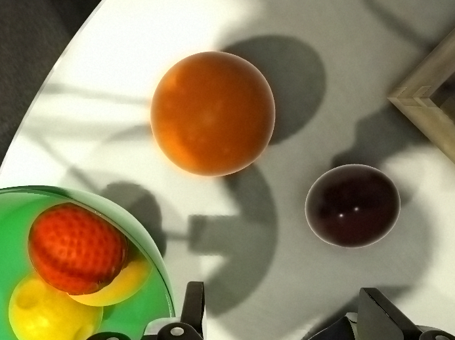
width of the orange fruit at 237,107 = 2.7 inches
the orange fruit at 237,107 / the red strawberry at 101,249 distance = 3.8 inches
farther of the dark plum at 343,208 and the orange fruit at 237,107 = the dark plum
